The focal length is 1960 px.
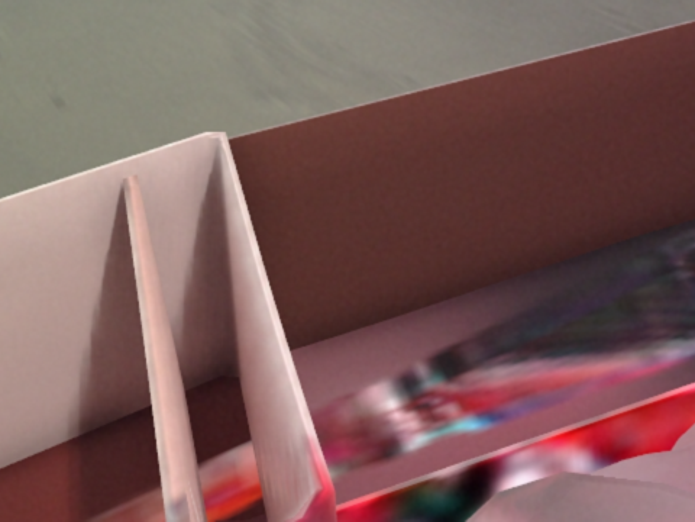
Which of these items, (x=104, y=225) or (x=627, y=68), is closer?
(x=104, y=225)

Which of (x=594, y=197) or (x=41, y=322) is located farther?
(x=594, y=197)

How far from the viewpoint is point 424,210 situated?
39.7cm

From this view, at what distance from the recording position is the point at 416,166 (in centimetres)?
39.4

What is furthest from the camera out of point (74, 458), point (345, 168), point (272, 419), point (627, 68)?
point (627, 68)

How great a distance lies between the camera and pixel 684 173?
426 mm

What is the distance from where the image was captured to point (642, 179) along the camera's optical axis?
0.42 metres

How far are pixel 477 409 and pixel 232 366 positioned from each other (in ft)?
0.17

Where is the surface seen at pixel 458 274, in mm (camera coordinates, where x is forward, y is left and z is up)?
(403, -23, -3)

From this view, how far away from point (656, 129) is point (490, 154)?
42mm

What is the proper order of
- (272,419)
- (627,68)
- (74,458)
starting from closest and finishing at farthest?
(272,419) → (74,458) → (627,68)

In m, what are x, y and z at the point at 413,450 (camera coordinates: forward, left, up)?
(0.338, -0.011, -0.032)

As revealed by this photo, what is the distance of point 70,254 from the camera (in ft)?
1.15

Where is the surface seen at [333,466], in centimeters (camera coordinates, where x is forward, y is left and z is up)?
(33.6, 0.2, -3.5)

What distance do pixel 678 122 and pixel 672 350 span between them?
0.07 metres

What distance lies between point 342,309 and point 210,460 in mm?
60

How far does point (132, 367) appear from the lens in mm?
364

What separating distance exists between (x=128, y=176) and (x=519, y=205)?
0.297ft

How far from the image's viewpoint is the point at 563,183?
412 mm

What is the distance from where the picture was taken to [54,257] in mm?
350

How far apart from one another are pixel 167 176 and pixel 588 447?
0.472 ft

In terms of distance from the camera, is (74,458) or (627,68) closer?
(74,458)

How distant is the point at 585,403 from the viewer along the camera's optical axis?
34.8 centimetres
